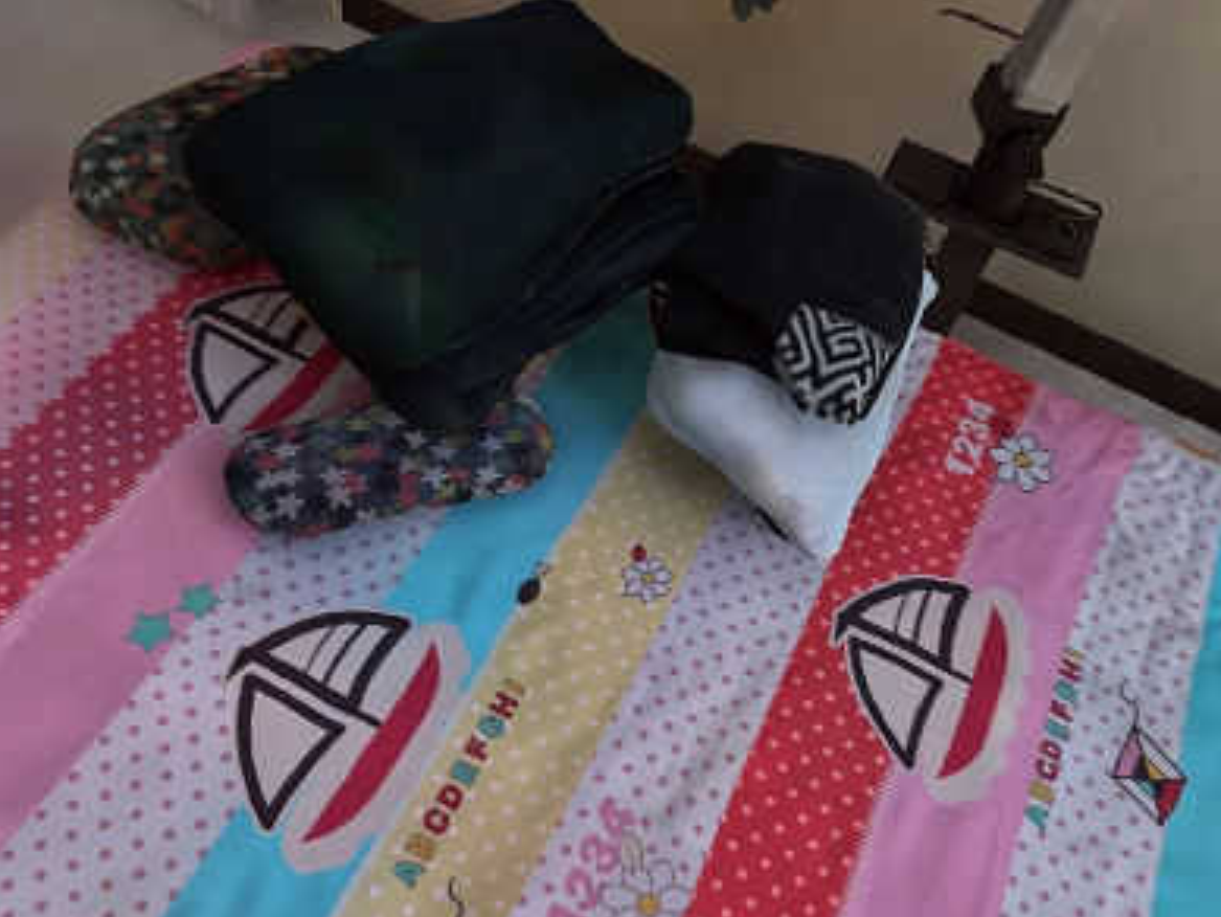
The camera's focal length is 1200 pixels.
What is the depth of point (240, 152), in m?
0.838
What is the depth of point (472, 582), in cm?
90.6
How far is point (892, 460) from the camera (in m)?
1.041
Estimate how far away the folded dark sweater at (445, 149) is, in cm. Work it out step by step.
Physical span ≈ 23.8 cm
Edge pixels: (350, 47), (555, 267)
Span in pixels = √((555 - 350)² + (267 - 47)²) = 301 px
Distance from the camera = focal length · physical span / span in pixels = 1200 · 23.8 / 301 = 94.9 cm
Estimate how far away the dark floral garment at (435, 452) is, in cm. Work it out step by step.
Physical span ≈ 24.8 cm
Edge pixels: (229, 494), (549, 430)
Span in pixels = √((549 - 229)² + (494 - 430)²) = 326 px
Distance from the camera = focal length · physical span / span in pixels = 1200 · 24.8 / 326 = 91.3 cm
